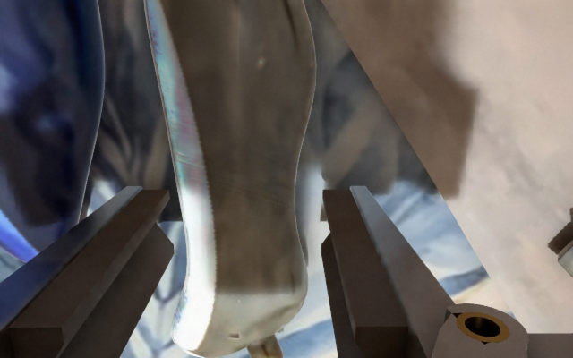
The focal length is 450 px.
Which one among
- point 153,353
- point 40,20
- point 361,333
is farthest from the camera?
point 153,353

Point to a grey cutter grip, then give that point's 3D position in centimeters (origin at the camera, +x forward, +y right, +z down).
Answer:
(232, 70), at (10.4, -1.3, -2.5)

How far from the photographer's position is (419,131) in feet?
0.407

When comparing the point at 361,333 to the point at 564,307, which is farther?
the point at 564,307

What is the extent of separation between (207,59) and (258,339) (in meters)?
0.089

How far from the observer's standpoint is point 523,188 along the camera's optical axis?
13.3cm

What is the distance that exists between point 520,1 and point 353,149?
2.18 inches

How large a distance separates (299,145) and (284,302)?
0.051m

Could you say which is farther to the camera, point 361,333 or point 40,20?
point 40,20

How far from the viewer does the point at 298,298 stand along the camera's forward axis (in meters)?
0.137

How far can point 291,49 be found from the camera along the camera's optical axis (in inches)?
4.05

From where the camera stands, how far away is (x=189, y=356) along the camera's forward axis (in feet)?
0.556

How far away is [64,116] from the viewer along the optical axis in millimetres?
108

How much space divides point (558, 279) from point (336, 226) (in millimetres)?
96

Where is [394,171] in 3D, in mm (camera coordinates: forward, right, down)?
(132, 32, -2)

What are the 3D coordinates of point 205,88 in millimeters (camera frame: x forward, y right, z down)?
(106, -19, -22)

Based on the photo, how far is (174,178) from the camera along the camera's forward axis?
13.4cm

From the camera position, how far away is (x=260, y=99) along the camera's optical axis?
0.352 ft
